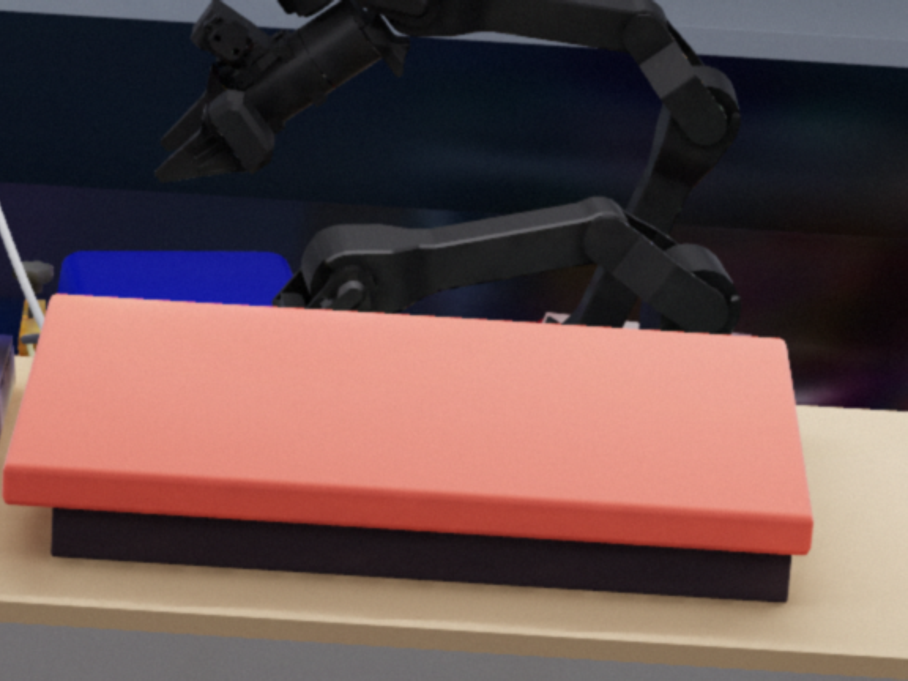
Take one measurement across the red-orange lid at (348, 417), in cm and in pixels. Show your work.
Physical span ≈ 44.0 cm
Opposite edges: (22, 397), (802, 447)
Apparent span = √((802 − 22)² + (447 − 397)²) = 782 px
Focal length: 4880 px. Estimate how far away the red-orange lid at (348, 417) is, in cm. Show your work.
Depth = focal length × physical span / apparent span = 4880 × 44.0 / 782 = 274.6 cm
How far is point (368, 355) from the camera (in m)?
2.848
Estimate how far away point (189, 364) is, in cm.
281.7
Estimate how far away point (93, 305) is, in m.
2.907
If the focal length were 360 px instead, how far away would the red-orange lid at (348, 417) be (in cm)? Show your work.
Depth = focal length × physical span / apparent span = 360 × 44.0 / 782 = 20.3 cm
